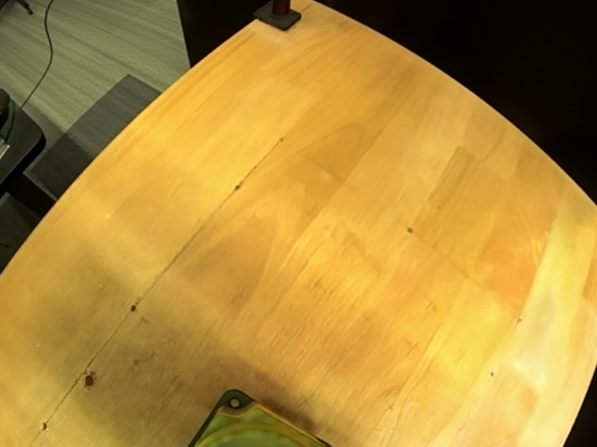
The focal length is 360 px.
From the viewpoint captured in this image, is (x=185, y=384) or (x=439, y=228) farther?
(x=439, y=228)

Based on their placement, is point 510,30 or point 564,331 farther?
point 510,30

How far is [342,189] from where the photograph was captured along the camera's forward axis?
0.339m

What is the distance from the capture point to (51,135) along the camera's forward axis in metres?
1.291

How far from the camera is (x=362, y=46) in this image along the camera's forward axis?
16.45 inches

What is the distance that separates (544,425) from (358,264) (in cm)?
27.3

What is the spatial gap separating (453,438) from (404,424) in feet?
0.184

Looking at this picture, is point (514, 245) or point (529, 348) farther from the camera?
point (514, 245)

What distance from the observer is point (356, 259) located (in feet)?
1.036

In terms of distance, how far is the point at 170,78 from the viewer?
1440 mm

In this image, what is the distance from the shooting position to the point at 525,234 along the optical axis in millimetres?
348

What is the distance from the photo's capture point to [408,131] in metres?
0.374

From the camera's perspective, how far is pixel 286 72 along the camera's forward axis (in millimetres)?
387

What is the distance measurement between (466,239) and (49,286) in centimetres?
40.8

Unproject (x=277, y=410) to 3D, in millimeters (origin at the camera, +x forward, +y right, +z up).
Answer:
(263, -15, -151)

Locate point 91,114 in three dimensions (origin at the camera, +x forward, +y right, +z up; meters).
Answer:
(1.342, -0.886, 0.502)

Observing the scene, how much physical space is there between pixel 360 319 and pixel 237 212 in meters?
0.143

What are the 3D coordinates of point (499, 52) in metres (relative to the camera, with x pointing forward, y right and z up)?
(0.384, 0.263, 0.225)

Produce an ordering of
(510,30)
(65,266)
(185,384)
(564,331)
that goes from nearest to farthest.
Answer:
(185,384) < (65,266) < (564,331) < (510,30)

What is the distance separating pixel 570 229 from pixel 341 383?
340 mm

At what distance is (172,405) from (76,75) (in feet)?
5.773

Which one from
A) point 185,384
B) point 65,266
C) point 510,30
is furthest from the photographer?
point 510,30

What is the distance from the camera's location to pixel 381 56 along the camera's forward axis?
0.415 meters
